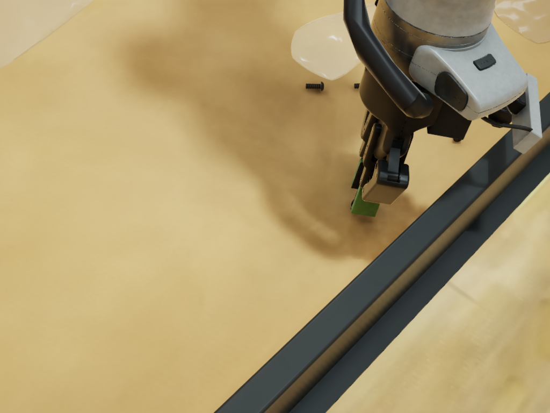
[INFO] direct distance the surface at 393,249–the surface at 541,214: 217 mm
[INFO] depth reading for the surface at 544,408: 758 mm
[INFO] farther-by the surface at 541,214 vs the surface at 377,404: 176 mm
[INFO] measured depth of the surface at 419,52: 728 mm
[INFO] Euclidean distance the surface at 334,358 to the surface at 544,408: 175 mm
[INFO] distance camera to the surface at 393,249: 761 mm
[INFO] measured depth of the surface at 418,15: 713 mm
